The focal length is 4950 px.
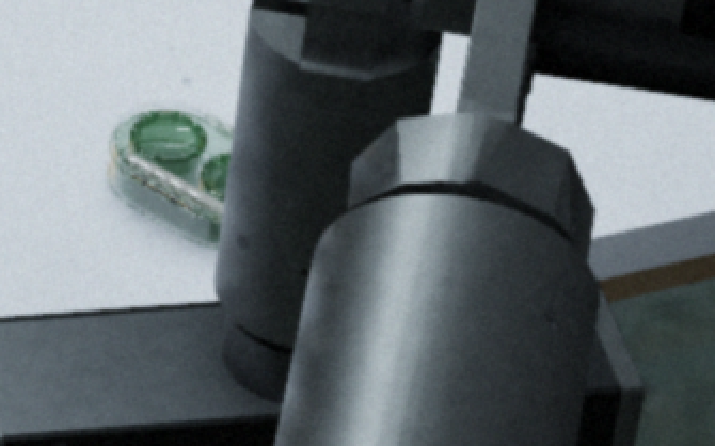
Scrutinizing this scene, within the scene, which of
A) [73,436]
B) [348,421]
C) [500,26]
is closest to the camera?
[348,421]

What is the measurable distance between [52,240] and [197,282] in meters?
0.05

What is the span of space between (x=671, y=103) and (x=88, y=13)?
0.661ft

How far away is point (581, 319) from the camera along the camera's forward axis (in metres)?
1.00

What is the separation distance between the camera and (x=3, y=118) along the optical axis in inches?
64.71

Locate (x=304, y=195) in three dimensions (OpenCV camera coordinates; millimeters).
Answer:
(-12, -6, 1104)

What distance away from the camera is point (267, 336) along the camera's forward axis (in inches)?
44.59

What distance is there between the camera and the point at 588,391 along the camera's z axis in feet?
3.82

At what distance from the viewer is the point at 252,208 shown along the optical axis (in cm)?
111.5

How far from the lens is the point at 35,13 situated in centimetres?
168.8

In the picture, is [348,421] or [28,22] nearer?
[348,421]

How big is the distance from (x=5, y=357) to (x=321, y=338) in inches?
7.10

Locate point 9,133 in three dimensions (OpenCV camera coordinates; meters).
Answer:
(-0.115, -0.030, 1.638)

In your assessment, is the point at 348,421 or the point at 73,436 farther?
the point at 73,436

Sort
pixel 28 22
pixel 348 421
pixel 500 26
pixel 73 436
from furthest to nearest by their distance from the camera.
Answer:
pixel 28 22, pixel 73 436, pixel 500 26, pixel 348 421

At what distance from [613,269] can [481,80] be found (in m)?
0.63

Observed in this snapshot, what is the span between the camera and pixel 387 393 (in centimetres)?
96.6

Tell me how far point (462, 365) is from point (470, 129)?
62mm

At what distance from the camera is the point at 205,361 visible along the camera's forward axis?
3.796 feet

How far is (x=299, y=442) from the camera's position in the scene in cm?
97.1

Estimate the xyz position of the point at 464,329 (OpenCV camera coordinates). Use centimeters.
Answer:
(2.1, 2.1, 97.5)

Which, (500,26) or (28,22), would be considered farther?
(28,22)

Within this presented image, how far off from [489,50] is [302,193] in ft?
0.29
